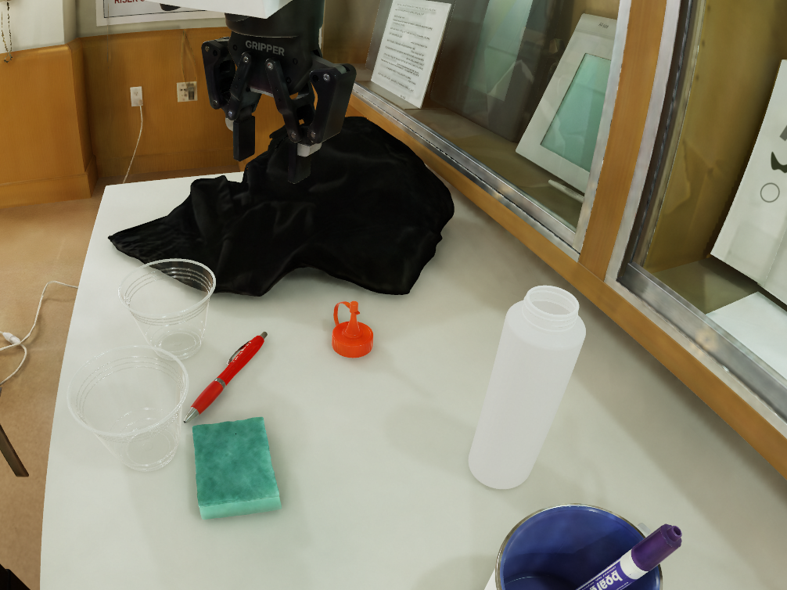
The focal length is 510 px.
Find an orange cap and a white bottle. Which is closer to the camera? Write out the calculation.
Orange cap: at (357, 339), depth ~ 49.5 cm
White bottle: at (549, 339), depth ~ 29.2 cm
Comparison: 29.2 < 49.5
Closer to the camera: white bottle
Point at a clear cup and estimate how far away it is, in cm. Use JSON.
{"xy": [115, 388], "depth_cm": 36.7}
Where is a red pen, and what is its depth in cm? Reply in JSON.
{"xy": [206, 394], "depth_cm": 41.4}
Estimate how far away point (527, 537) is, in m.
0.257
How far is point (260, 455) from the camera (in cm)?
35.3
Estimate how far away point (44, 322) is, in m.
1.604
